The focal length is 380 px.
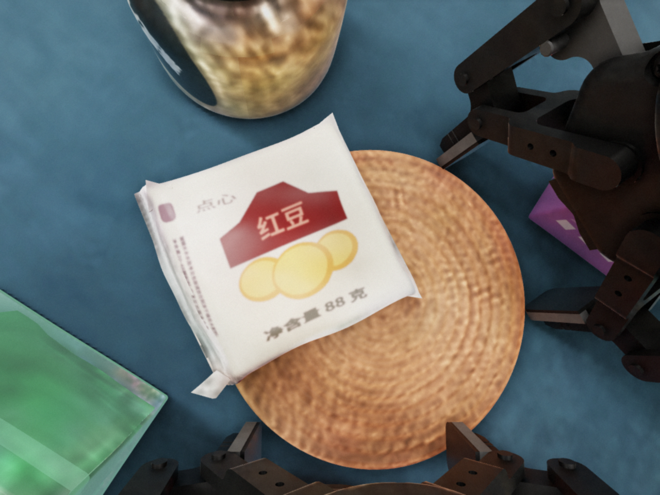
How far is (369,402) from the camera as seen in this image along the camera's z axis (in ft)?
0.596

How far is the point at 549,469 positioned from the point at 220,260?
13.6cm

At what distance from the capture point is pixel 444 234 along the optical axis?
19.9 centimetres

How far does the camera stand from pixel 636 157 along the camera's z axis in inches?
4.51

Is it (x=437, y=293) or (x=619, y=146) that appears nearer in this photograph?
(x=619, y=146)

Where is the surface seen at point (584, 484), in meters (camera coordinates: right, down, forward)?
(0.077, 0.071, 0.116)

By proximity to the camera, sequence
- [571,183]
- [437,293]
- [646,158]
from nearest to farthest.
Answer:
[646,158] < [571,183] < [437,293]

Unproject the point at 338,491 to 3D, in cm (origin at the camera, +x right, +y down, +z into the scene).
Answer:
(0.1, 4.1, 6.5)

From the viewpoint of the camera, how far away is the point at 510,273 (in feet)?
0.662

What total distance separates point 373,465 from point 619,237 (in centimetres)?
13.9

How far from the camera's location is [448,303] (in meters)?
0.194

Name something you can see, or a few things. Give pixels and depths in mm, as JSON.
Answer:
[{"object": "white snack packet", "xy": [231, 235], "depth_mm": 149}]

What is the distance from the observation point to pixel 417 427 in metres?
0.184

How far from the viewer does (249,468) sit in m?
0.115

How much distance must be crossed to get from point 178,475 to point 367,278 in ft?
0.319

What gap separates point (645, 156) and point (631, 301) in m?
0.053

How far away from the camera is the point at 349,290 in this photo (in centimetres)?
15.4

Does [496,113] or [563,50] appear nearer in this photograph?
[563,50]
